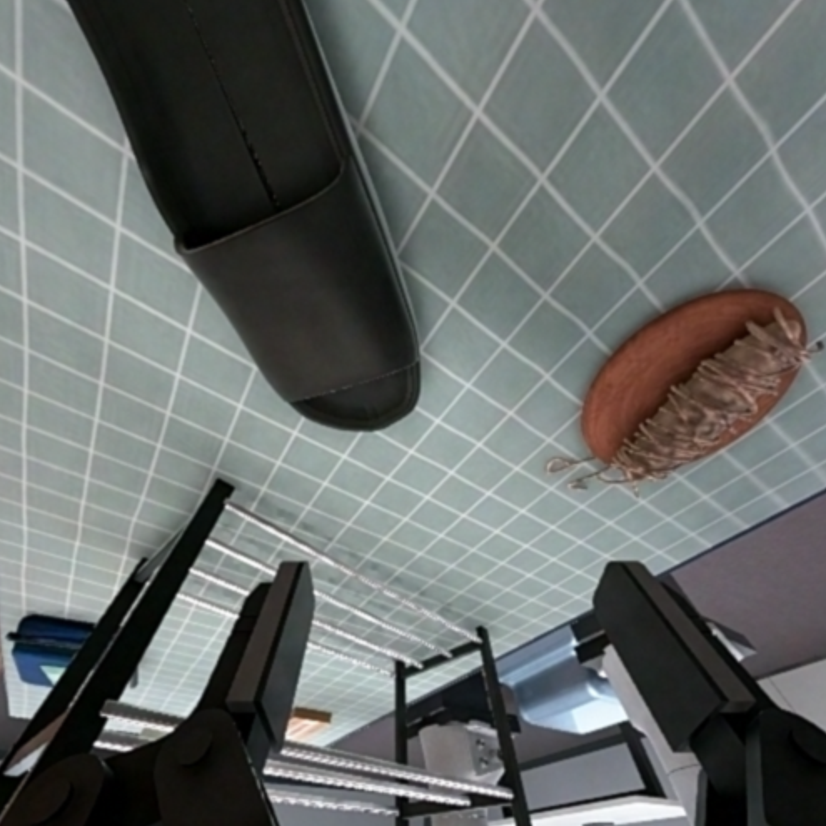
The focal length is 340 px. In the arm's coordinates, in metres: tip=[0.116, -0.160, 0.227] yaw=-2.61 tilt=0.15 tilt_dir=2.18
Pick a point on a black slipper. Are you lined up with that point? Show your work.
Black slipper: at (209, 57)
Spot straight below the gripper: (420, 366)
Offset right in the picture ≈ -0.094 m
Offset up in the picture ≈ 0.136 m
Picture right, in the arm's axes = (cos(yaw), sin(yaw)) = (cos(-2.61), sin(-2.61)) = (-0.862, -0.507)
Picture up, in the arm's axes = (-sin(yaw), cos(yaw)) = (0.507, -0.862)
Move = offset right × picture right + offset up × picture up = -0.094 × (-0.862, -0.507) + 0.136 × (0.507, -0.862) = (0.150, -0.070) m
Target = tip + move = (0.116, -0.160) + (0.150, -0.070) = (0.266, -0.230) m
Length of the move = √(0.150² + (-0.070)²) = 0.166 m
Lined up (within 0.02 m)? 0.166 ≥ 0.02, so no
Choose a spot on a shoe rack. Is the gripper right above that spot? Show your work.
Shoe rack: at (39, 745)
Spot straight below the gripper: (420, 366)
Offset right in the picture ≈ -0.235 m
Offset up in the picture ≈ -0.171 m
Picture right, in the arm's axes = (cos(yaw), sin(yaw)) = (cos(-2.61), sin(-2.61)) = (-0.862, -0.507)
Picture up, in the arm's axes = (-sin(yaw), cos(yaw)) = (0.507, -0.862)
Move = offset right × picture right + offset up × picture up = -0.235 × (-0.862, -0.507) + (-0.171) × (0.507, -0.862) = (0.116, 0.267) m
Target = tip + move = (0.116, -0.160) + (0.116, 0.267) = (0.232, 0.107) m
Length of the move = √(0.116² + 0.267²) = 0.291 m
Lined up (within 0.02 m)? 0.291 ≥ 0.02, so no
